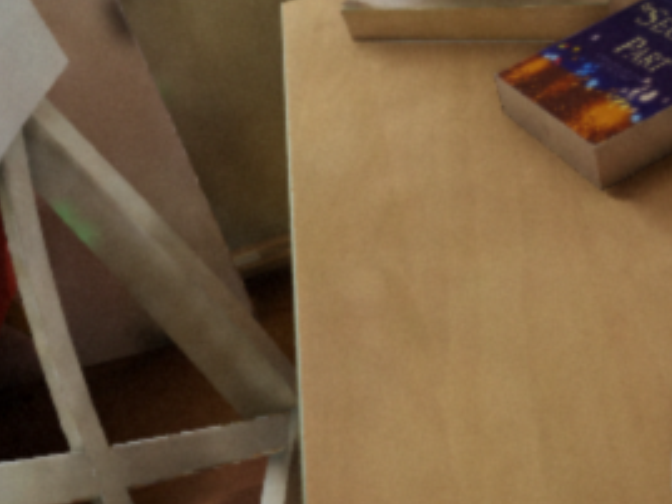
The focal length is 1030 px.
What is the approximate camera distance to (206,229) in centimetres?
164.3

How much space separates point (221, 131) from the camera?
5.617 ft

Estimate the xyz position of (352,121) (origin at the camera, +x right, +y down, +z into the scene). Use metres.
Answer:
(0.010, -0.080, 0.625)

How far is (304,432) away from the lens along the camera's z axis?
440 millimetres

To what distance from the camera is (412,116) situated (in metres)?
0.606

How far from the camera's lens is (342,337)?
1.566 ft

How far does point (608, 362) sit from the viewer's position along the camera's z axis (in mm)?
410

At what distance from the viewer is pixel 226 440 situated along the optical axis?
2.231 feet

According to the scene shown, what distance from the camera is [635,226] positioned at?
464 millimetres

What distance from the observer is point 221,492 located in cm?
148.0
